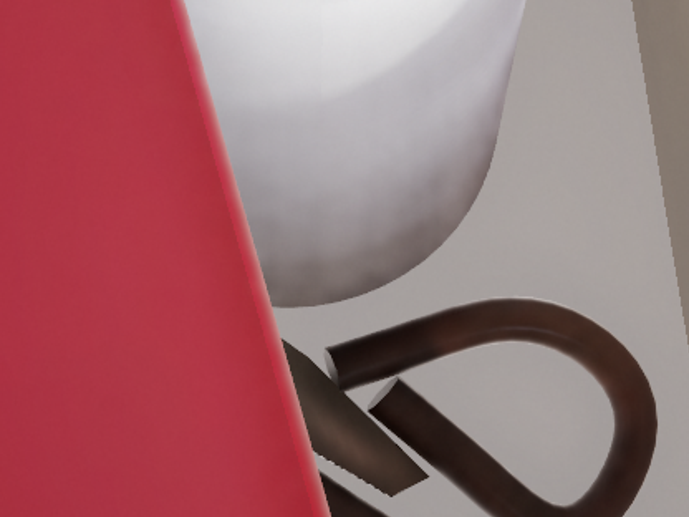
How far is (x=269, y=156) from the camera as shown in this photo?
0.20 metres

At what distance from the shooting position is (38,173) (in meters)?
0.11

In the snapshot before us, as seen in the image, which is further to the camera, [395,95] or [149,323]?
[395,95]

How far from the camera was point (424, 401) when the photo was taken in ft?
0.85

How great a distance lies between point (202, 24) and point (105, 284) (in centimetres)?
6.3

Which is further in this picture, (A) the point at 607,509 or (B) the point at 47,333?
(A) the point at 607,509

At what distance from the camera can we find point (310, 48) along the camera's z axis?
0.561 ft

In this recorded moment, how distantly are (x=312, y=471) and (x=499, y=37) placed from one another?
0.09 meters

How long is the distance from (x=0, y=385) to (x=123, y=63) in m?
0.01

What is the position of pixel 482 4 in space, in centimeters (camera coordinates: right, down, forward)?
(1.0, -1.9, 18.0)

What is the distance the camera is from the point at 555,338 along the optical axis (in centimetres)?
26.1

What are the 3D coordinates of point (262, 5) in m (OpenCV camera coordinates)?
(-0.006, -0.017, 0.165)

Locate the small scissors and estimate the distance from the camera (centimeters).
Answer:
(403, 350), 25.8 centimeters

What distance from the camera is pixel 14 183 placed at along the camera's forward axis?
108mm

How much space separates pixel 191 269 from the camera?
0.11m

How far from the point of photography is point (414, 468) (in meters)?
0.26

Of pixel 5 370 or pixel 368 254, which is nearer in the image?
pixel 5 370
